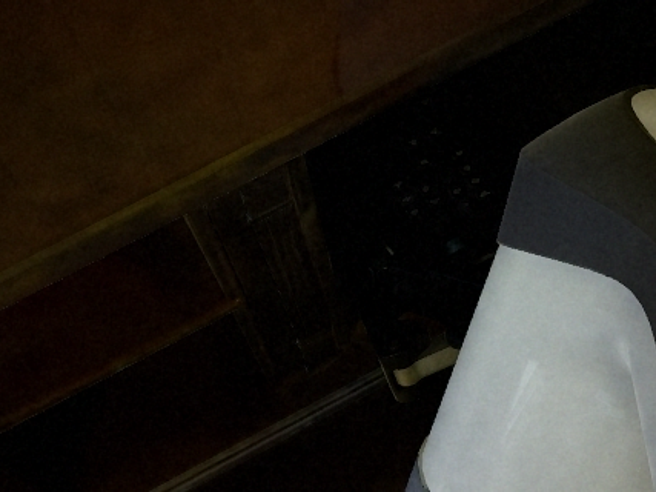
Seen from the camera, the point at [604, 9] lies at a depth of 23.0 inches.
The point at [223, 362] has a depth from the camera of 25.3 inches.
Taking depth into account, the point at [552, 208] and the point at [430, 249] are 11.9 inches apart.
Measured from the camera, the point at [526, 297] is 11.9 inches away.
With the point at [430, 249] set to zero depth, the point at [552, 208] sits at -11.9 inches.
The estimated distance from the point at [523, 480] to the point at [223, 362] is 14.0 inches.
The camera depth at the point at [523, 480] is 11.9 inches.
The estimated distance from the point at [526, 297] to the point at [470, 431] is 1.5 inches.
